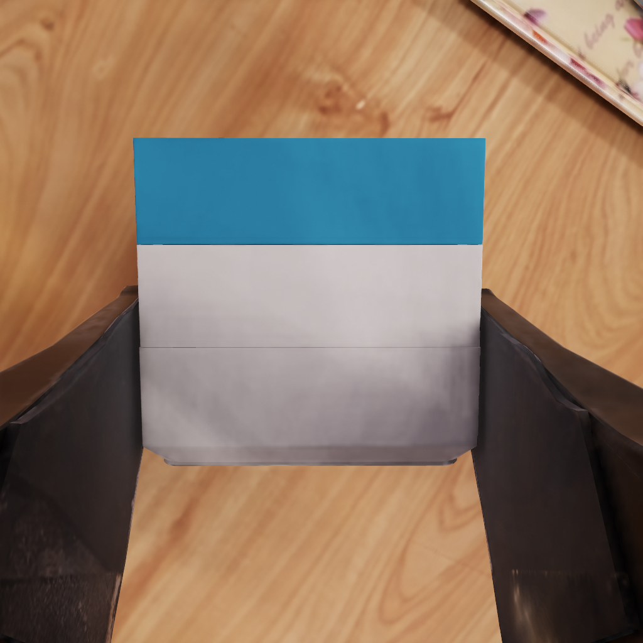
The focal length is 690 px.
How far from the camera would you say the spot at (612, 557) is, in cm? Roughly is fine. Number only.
8

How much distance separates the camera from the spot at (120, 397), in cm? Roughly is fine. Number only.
12

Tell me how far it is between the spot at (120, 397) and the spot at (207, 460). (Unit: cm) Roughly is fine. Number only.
2

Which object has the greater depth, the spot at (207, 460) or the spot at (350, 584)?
spot at (350, 584)

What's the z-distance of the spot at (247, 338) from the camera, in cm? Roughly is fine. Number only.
13

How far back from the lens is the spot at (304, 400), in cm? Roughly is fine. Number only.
13

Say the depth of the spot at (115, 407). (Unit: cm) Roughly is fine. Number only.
12

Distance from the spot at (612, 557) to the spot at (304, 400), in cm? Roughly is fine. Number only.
6

